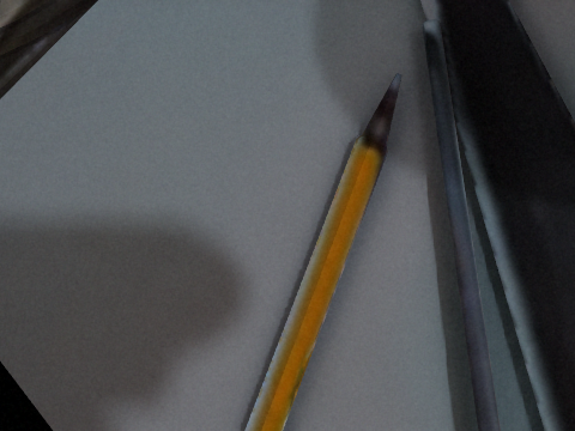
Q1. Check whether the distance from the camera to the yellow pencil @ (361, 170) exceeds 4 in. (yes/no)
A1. yes

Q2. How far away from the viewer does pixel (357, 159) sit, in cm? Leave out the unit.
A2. 27.5

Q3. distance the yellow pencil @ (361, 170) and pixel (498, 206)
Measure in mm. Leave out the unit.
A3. 42

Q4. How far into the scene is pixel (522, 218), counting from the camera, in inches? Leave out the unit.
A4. 10.4

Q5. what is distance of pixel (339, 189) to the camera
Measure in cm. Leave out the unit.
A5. 27.5

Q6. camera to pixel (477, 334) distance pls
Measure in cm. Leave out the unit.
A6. 25.2

